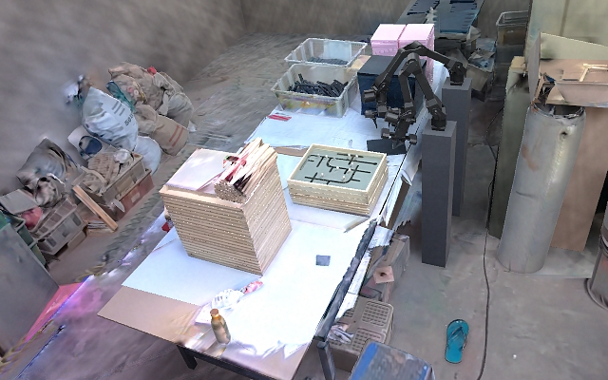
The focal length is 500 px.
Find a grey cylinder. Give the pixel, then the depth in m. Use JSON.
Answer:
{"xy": [540, 152], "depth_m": 2.340}

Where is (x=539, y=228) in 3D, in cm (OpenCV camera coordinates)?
(123.3, 20.2, 259.9)

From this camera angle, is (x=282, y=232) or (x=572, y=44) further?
(x=572, y=44)

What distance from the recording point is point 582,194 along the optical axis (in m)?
2.650

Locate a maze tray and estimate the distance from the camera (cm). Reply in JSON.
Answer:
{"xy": [380, 157], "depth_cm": 241.1}

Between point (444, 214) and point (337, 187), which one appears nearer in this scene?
point (337, 187)

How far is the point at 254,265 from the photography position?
209.8 centimetres

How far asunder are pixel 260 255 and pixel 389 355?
2.197 feet

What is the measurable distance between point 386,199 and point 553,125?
32.24 inches

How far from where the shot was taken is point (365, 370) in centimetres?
199.9

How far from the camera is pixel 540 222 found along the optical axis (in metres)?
2.573

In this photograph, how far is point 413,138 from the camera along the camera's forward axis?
2510 mm

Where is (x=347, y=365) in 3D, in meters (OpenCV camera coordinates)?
(0.216, 0.877, 2.479)

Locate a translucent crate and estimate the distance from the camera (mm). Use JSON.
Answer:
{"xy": [286, 103], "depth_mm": 3101}

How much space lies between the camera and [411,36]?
9.337 ft

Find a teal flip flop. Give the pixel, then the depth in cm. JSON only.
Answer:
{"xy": [453, 342], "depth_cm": 254.9}

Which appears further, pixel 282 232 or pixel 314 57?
pixel 314 57

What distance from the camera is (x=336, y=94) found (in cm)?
307.3

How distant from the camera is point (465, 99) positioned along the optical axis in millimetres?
2715

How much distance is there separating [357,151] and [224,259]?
0.838 meters

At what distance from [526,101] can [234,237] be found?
5.277ft
